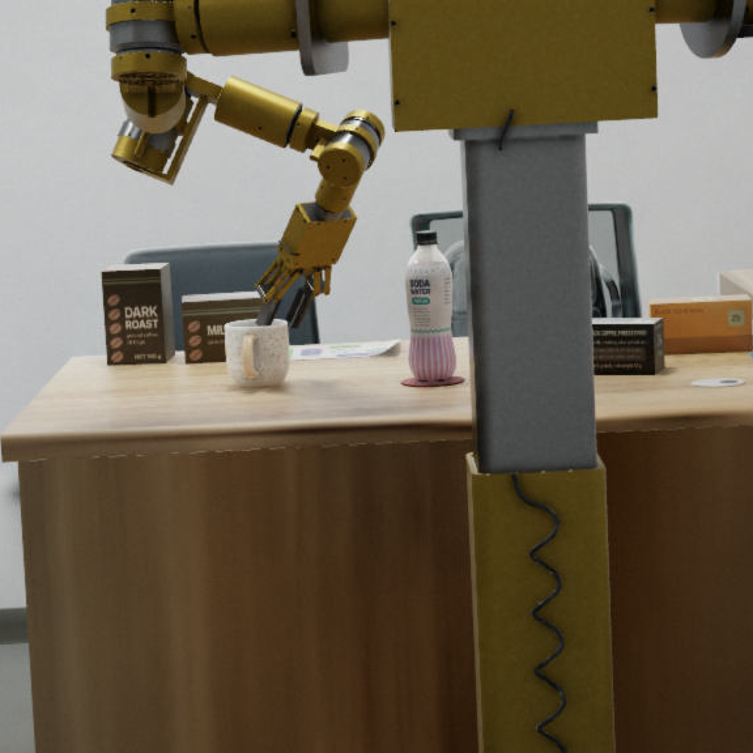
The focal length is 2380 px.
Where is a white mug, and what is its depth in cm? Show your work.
Position in the image: (262, 360)
Edges: (226, 353), (288, 353)
Size in the image = 288 − 226 = 62 px
Real size ≈ 9.1 cm
Distance from the camera = focal length × real size / size in the image = 2380 × 9.1 / 62 = 349.3 cm
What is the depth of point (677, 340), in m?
3.563
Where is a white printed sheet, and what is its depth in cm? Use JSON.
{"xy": [354, 349], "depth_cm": 381.2}
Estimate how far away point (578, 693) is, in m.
2.878
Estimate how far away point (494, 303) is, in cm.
282.2
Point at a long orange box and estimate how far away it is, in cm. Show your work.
Position in the image: (719, 320)
Edges: (699, 296), (701, 354)
Size in the image = √((701 − 699)² + (354 − 296)²) = 58 px
Real size ≈ 8.7 cm
Distance from the camera = focal length × real size / size in the image = 2380 × 8.7 / 58 = 357.0 cm
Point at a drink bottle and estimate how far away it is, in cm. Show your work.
Position in the image: (428, 306)
Edges: (427, 241), (432, 380)
Size in the image = √((432 − 427)² + (380 − 241)²) = 139 px
Real size ≈ 19.7 cm
Distance from the camera = focal length × real size / size in the image = 2380 × 19.7 / 139 = 337.3 cm
